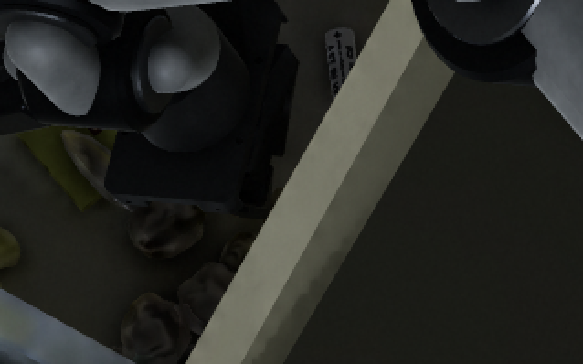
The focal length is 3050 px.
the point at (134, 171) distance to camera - 4.5 ft
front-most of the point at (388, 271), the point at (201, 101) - the point at (201, 101)
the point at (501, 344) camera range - 7.8 ft
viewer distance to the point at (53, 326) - 4.3 ft
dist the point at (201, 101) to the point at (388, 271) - 3.5 ft
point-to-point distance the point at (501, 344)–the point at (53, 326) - 3.6 ft
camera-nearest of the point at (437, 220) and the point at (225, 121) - the point at (225, 121)
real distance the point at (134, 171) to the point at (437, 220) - 3.4 ft
